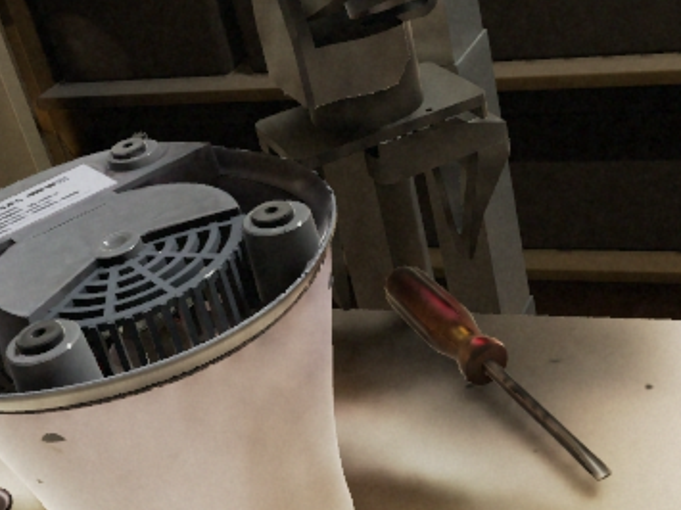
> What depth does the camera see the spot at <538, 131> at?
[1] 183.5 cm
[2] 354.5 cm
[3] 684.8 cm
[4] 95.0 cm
1
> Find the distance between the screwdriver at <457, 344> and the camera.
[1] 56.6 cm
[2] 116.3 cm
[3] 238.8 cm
1
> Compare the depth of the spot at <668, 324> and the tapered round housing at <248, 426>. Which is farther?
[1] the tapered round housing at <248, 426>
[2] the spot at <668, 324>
2
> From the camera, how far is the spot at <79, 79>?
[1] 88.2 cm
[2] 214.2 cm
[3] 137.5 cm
2
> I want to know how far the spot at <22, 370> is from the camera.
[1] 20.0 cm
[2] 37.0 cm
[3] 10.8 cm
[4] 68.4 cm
2
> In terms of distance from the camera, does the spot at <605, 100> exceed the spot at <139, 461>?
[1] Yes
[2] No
1
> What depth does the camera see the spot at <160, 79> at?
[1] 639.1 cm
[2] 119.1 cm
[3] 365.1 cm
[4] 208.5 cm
4
